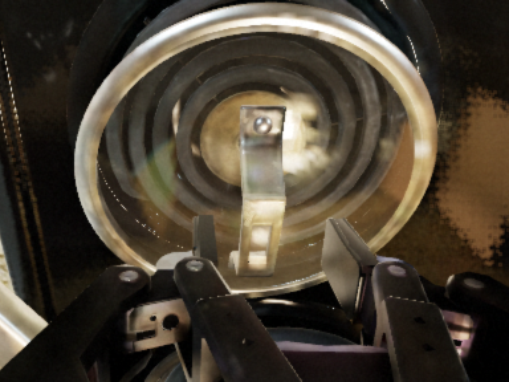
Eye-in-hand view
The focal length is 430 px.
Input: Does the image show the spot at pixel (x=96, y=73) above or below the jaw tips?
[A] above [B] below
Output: [A]
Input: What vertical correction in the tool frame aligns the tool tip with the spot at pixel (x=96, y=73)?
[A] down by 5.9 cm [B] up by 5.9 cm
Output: [B]
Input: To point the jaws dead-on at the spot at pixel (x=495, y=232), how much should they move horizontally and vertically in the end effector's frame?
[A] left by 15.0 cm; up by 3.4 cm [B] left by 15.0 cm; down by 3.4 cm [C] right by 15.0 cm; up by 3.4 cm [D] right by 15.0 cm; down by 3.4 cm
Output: [D]
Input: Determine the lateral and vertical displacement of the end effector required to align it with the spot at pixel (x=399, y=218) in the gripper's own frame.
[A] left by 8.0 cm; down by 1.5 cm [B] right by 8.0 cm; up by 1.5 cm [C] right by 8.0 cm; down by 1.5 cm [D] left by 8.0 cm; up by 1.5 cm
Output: [C]
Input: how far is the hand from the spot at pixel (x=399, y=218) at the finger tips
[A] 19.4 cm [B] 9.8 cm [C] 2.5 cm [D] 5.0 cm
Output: [B]
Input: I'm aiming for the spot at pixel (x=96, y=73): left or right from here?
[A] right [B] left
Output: [B]
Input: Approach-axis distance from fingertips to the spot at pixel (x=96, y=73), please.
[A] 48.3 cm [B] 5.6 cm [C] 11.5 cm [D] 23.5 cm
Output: [B]
